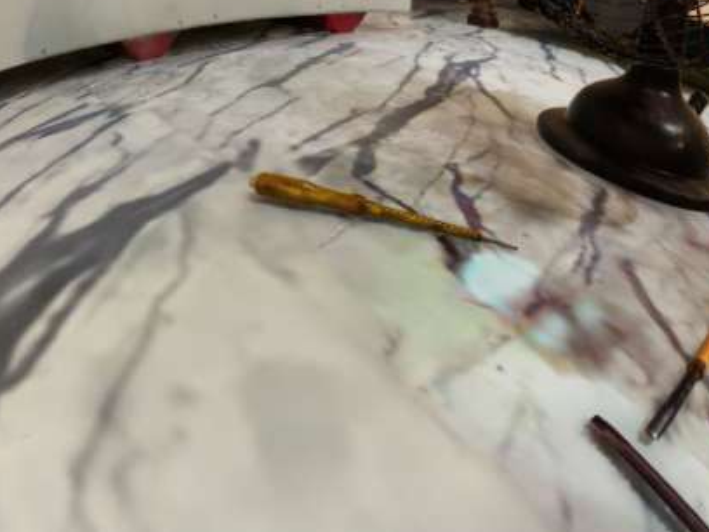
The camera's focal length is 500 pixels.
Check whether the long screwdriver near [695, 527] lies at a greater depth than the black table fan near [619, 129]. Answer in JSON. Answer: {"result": false}
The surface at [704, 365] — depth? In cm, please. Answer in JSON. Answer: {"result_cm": 21.1}
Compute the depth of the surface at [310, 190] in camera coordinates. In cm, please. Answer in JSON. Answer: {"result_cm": 31.4}
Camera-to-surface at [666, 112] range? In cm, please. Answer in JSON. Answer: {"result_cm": 39.5}
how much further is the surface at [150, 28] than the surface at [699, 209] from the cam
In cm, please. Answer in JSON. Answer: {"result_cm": 32.0}
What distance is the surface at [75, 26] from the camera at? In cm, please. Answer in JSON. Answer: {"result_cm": 62.0}
